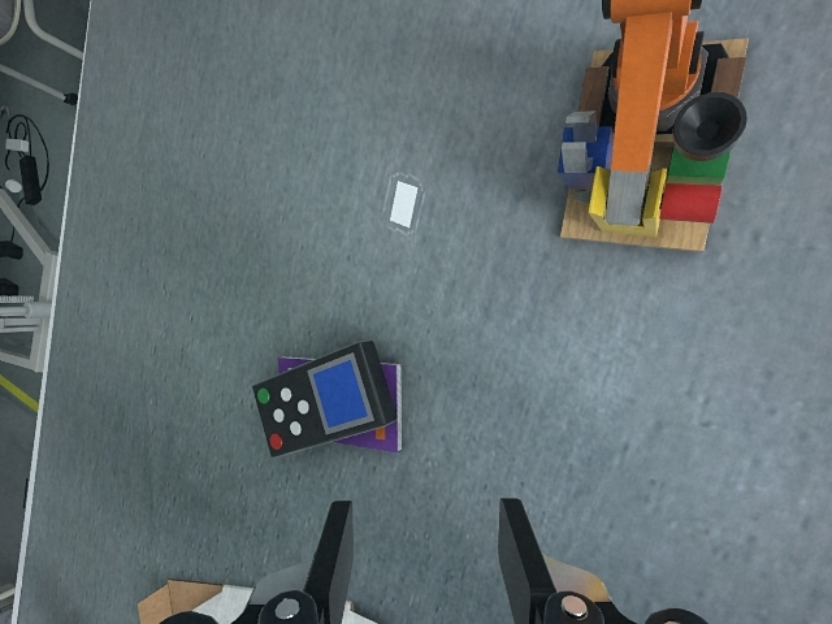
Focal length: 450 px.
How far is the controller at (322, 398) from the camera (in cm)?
32.0
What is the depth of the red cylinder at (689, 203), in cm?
17.8
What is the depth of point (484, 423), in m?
0.294
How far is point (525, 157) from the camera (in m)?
0.278
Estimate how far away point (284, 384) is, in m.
0.340
